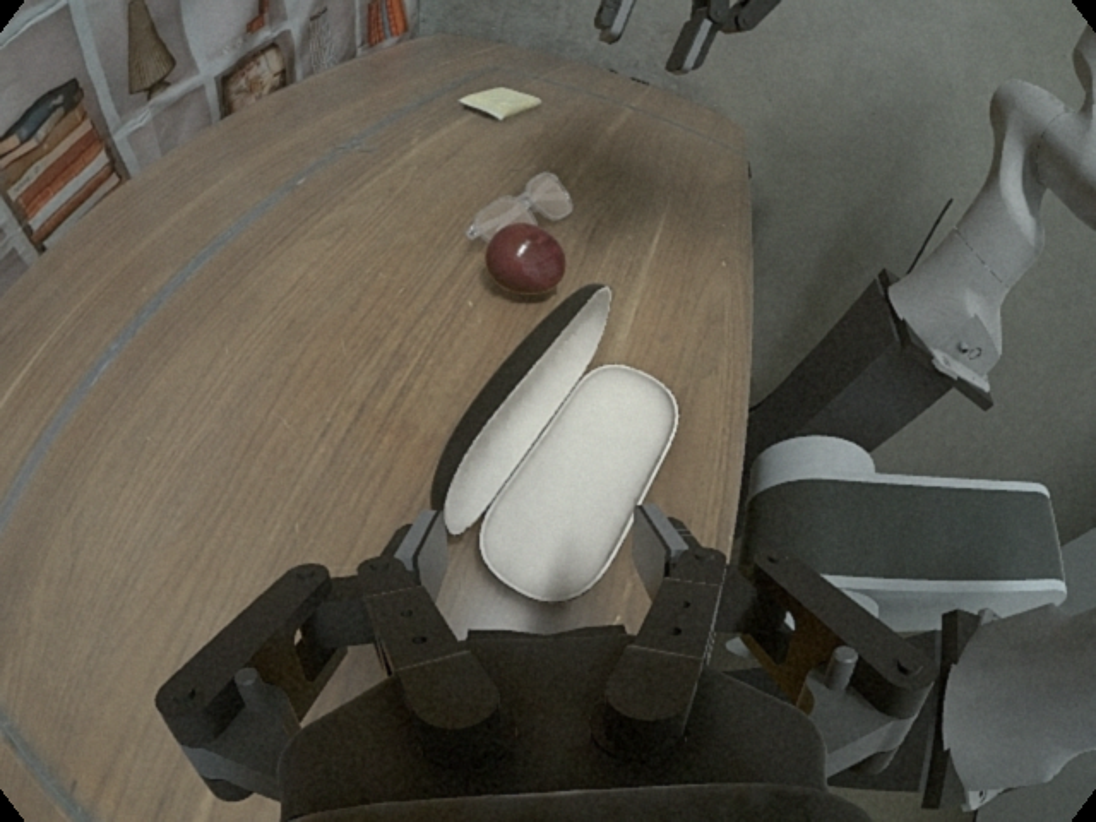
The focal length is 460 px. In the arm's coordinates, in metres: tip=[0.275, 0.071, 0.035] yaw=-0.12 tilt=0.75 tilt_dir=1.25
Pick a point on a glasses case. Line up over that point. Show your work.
Glasses case: at (608, 463)
Where the gripper would land: (509, 582)
Offset right in the picture ≈ 0.062 m
Offset up in the picture ≈ 0.074 m
Picture right, in the arm's axes = (cos(yaw), sin(yaw)) = (cos(-0.12), sin(-0.12)) = (0.993, -0.120)
Picture up, in the arm's axes = (-sin(yaw), cos(yaw)) = (0.120, 0.993)
Move = offset right × picture right + offset up × picture up = 0.062 × (0.993, -0.120) + 0.074 × (0.120, 0.993) = (0.070, 0.066) m
New position = tip + move = (0.275, 0.071) + (0.070, 0.066) = (0.345, 0.137) m
Distance to move = √(0.070² + 0.066²) = 0.096 m
Lined up before the move (within 0.02 m)? 0.096 ≥ 0.02, so no
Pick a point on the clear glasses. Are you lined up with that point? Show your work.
Clear glasses: at (512, 211)
Where the gripper would land: (509, 582)
Offset right in the picture ≈ -0.001 m
Offset up in the picture ≈ 0.293 m
Picture right, in the arm's axes = (cos(yaw), sin(yaw)) = (cos(-0.12), sin(-0.12)) = (0.993, -0.120)
Picture up, in the arm's axes = (-sin(yaw), cos(yaw)) = (0.120, 0.993)
Move = offset right × picture right + offset up × picture up = -0.001 × (0.993, -0.120) + 0.293 × (0.120, 0.993) = (0.034, 0.291) m
New position = tip + move = (0.275, 0.071) + (0.034, 0.291) = (0.309, 0.362) m
Distance to move = √(0.034² + 0.291²) = 0.293 m
Lined up (within 0.02 m)? 0.293 ≥ 0.02, so no
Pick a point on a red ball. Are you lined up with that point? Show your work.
Red ball: at (540, 269)
Where the gripper would land: (509, 582)
Offset right in the picture ≈ 0.018 m
Offset up in the picture ≈ 0.205 m
Picture right, in the arm's axes = (cos(yaw), sin(yaw)) = (cos(-0.12), sin(-0.12)) = (0.993, -0.120)
Picture up, in the arm's axes = (-sin(yaw), cos(yaw)) = (0.120, 0.993)
Move = offset right × picture right + offset up × picture up = 0.018 × (0.993, -0.120) + 0.205 × (0.120, 0.993) = (0.042, 0.201) m
New position = tip + move = (0.275, 0.071) + (0.042, 0.201) = (0.317, 0.272) m
Distance to move = √(0.042² + 0.201²) = 0.205 m
Lined up (within 0.02 m)? 0.205 ≥ 0.02, so no
